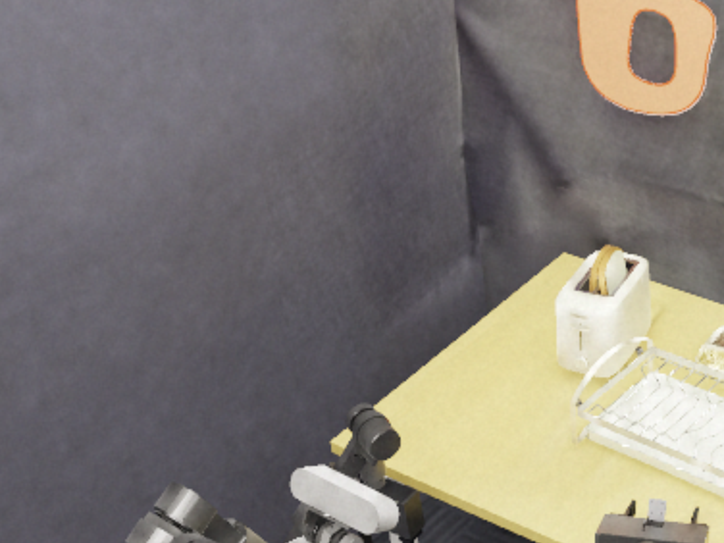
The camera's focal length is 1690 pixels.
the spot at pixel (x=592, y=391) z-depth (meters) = 3.3
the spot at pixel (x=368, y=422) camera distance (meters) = 2.9
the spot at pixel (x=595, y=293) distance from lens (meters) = 3.3
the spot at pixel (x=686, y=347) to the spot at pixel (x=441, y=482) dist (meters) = 0.6
